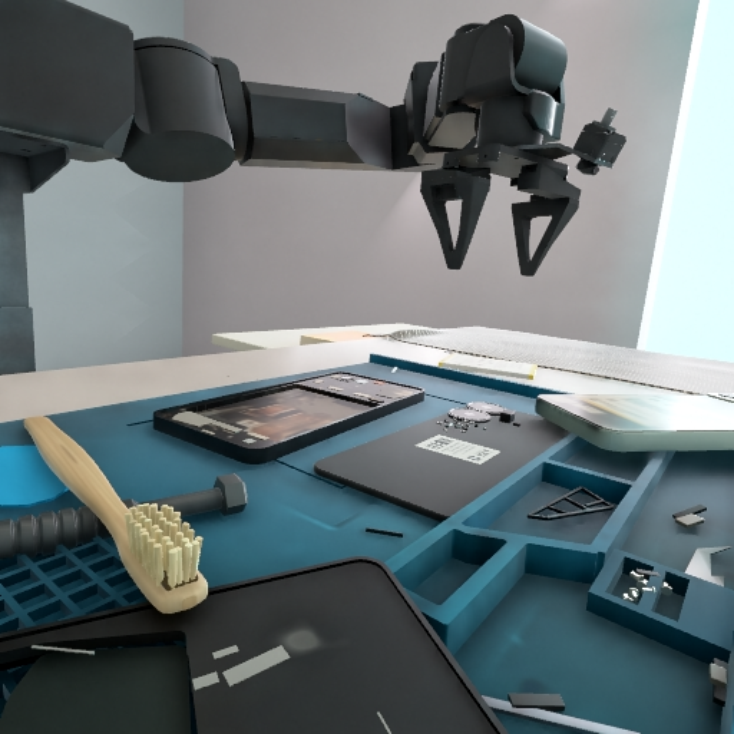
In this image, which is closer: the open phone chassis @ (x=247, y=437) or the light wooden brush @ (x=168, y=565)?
light wooden brush
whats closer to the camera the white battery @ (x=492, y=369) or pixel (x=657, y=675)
pixel (x=657, y=675)
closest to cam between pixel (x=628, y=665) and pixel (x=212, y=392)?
pixel (x=628, y=665)
